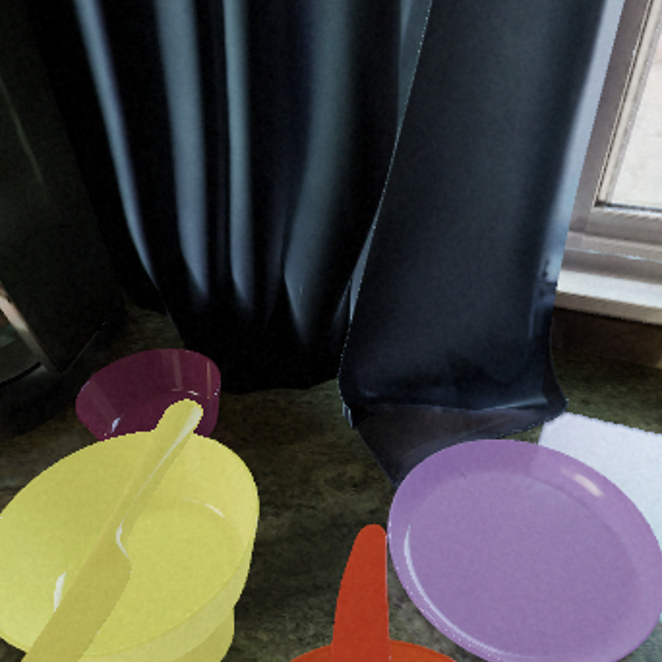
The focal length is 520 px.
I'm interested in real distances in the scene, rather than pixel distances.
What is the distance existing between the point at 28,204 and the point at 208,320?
193 mm

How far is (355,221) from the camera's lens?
0.46 meters

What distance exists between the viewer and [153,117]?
1.892 ft

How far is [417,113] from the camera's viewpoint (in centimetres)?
39.0

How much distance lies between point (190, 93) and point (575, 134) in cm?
33.9

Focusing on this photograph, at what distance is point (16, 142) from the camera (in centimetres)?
47.0

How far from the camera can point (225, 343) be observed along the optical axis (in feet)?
1.89

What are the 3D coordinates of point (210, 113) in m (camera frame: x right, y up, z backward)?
(-0.102, 0.184, -0.498)

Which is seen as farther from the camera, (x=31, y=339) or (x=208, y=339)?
(x=208, y=339)

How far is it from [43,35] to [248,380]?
0.38 m

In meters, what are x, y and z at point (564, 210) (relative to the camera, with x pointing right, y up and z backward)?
(0.165, 0.080, -0.366)

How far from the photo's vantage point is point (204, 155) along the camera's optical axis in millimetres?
523

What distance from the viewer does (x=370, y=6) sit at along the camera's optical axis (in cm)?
38.4

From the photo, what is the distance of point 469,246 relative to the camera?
0.39 metres

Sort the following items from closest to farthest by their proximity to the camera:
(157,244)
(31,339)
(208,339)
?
1. (31,339)
2. (208,339)
3. (157,244)

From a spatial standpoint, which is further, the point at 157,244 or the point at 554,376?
the point at 157,244

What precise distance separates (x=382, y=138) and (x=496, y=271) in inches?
5.29
